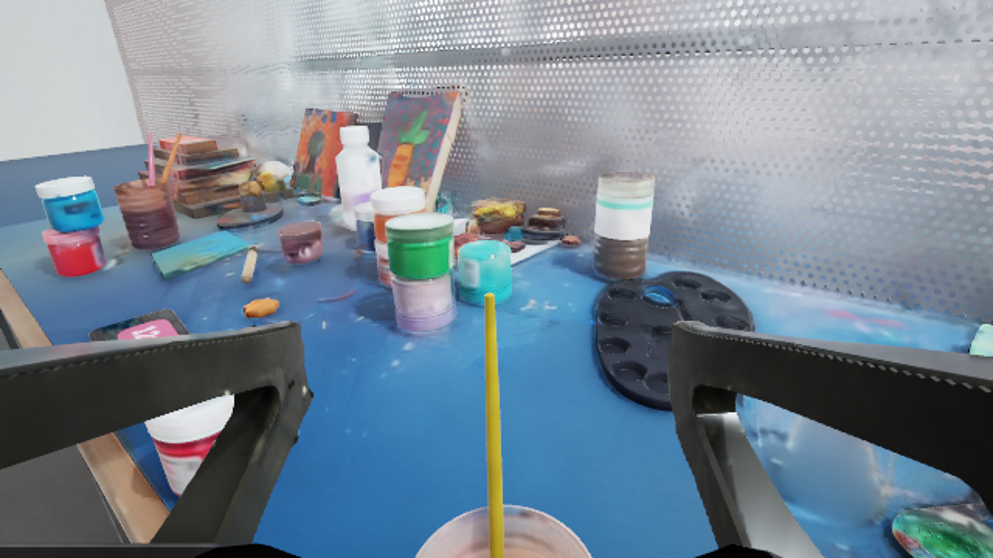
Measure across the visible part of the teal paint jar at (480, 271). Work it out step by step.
Physical size ~ 5.5 cm
Endpoints: (459, 273), (510, 270)
Size in pixels = sqrt((510 - 459)**2 + (273 - 270)**2) = 51 px
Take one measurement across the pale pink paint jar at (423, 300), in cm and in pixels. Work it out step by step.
Physical size ~ 5.9 cm
Endpoints: (394, 303), (454, 298)
Size in pixels = sqrt((454 - 394)**2 + (303 - 298)**2) = 60 px
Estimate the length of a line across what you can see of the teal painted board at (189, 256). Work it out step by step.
Physical size ~ 12.0 cm
Endpoints: (156, 268), (241, 239)
Size in pixels = sqrt((241 - 156)**2 + (268 - 239)**2) = 90 px
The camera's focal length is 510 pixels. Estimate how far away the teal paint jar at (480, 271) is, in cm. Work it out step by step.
Distance = focal length * physical size / size in pixels = 510 * 5.5 / 51 = 55.0 cm
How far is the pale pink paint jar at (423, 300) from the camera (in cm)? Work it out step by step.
Distance = focal length * physical size / size in pixels = 510 * 5.9 / 60 = 50.1 cm
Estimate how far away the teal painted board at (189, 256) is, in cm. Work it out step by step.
Distance = focal length * physical size / size in pixels = 510 * 12.0 / 90 = 68.0 cm
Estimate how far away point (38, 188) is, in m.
0.631
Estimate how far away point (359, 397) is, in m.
0.405
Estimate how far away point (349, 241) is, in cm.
76.9
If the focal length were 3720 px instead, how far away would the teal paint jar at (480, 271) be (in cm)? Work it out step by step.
Distance = focal length * physical size / size in pixels = 3720 * 5.5 / 51 = 401.2 cm
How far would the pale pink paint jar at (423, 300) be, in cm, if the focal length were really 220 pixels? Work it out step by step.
Distance = focal length * physical size / size in pixels = 220 * 5.9 / 60 = 21.6 cm
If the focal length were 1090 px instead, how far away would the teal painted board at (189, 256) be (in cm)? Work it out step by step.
Distance = focal length * physical size / size in pixels = 1090 * 12.0 / 90 = 145.3 cm
